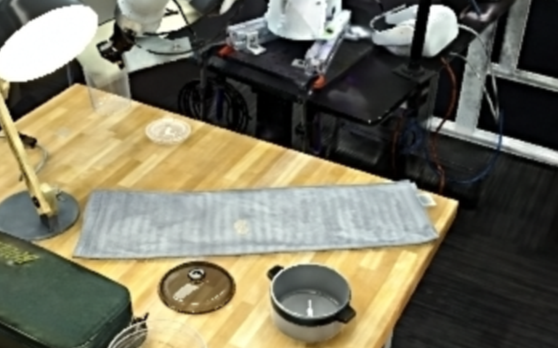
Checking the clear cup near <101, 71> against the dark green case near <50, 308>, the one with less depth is the dark green case.
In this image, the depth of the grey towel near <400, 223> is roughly 1.51 m.
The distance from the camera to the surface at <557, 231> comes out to 2.74 m.
